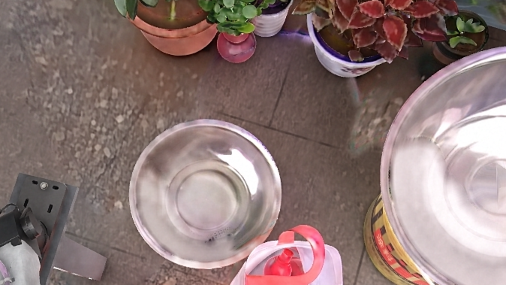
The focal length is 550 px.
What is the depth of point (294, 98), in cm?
138.0
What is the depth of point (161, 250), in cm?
120.8
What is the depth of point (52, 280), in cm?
129.2
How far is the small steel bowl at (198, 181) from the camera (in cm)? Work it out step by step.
Real size ≈ 34.5 cm
Opposite edges: (129, 194), (281, 194)
Apparent size = 281 − 129 = 152 px
Distance = focal length × real size ÷ apparent size = 550 × 34.5 ÷ 152 = 124.8 cm
